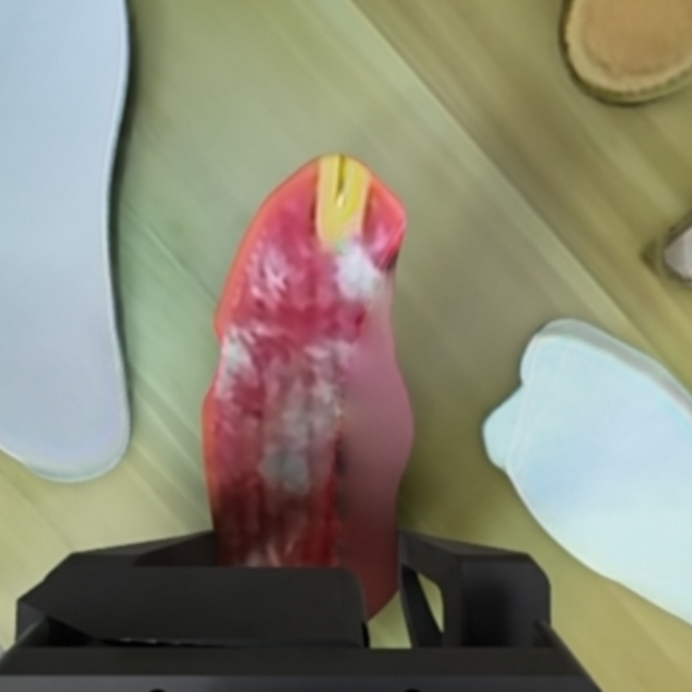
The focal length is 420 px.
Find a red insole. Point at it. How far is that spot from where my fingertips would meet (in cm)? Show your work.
Where the fingertips would meet: at (309, 545), depth ≈ 16.8 cm
Red insole: at (327, 267), depth ≈ 13.7 cm
Ahead = object depth - fingertip depth = 13.7 - 16.8 = -3.1 cm
Right of the fingertips ≈ 0.7 cm
Down from the fingertips ≈ -10.6 cm
Total distance = √(ahead² + right² + down²) = √((-3.1)² + 0.7² + (-10.6)²) = 11.1 cm
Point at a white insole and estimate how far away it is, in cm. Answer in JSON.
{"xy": [677, 525], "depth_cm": 17.7}
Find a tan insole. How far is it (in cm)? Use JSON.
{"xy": [669, 19], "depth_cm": 15.6}
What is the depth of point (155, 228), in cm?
18.0
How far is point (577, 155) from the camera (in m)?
0.172
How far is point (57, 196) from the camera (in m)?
0.168
